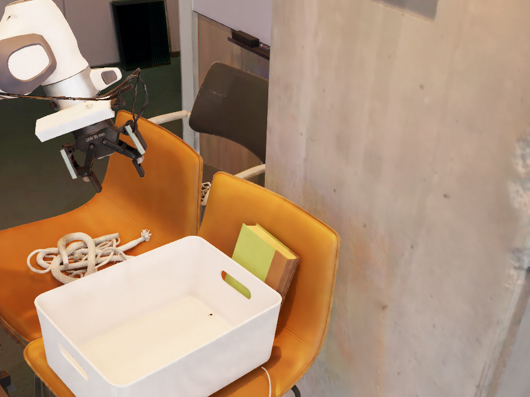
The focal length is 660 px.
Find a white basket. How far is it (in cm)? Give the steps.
Pixel: (152, 363)
Endpoints: (62, 381), (249, 271)
Size in the image = sqrt((249 - 62)**2 + (381 - 271)**2) = 217 px
Actual size ~ 41.3 cm
Depth = focal length * actual size / size in the image = 660 * 41.3 / 217 = 125.6 cm
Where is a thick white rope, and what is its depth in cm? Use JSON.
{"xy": [55, 267], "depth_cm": 154.9}
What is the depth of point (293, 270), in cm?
133.1
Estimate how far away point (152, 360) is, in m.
1.32
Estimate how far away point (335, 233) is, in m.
1.27
